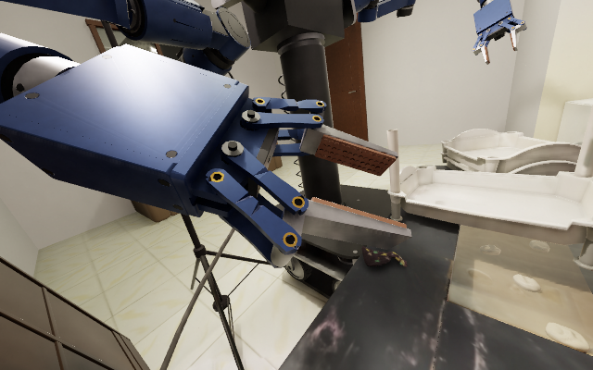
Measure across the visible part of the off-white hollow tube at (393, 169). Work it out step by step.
Actual size ≈ 18.0 cm
Opposite edges: (392, 129), (395, 193)
Apparent size = √((395 - 392)² + (193 - 129)²) = 64 px
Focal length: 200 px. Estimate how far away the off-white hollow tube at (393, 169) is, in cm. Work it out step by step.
Depth = focal length · actual size / apparent size = 200 · 18.0 / 64 = 56.2 cm
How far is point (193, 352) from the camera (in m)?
0.760
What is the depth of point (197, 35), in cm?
28.3
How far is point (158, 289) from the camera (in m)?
1.121
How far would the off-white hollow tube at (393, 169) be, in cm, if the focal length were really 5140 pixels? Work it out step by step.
Depth = focal length · actual size / apparent size = 5140 · 18.0 / 64 = 1445.6 cm
